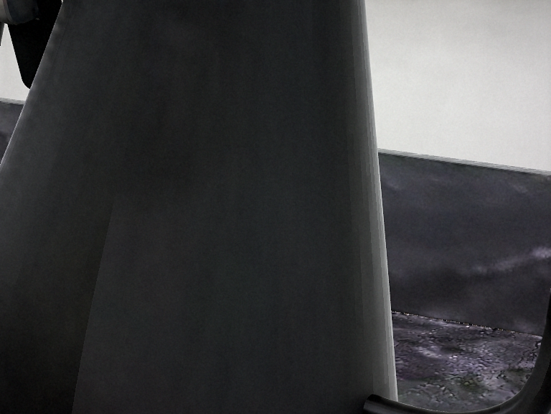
How far does the surface at (x=327, y=90) lie from the point of view of this shot in millimetres? Answer in a sentence.
=> The surface at (x=327, y=90) lies at roughly 400 mm from the camera.
Give me the range from the camera to the surface at (x=258, y=127). Give it in millimetres. Answer in a sentence.
=> The image puts the surface at (x=258, y=127) at a depth of 388 mm.
which is deeper the surface at (x=520, y=103) or the surface at (x=89, y=298)
Answer in a sentence.
=> In terms of distance to the camera, between the surface at (x=520, y=103) and the surface at (x=89, y=298) the larger belongs to the surface at (x=520, y=103).
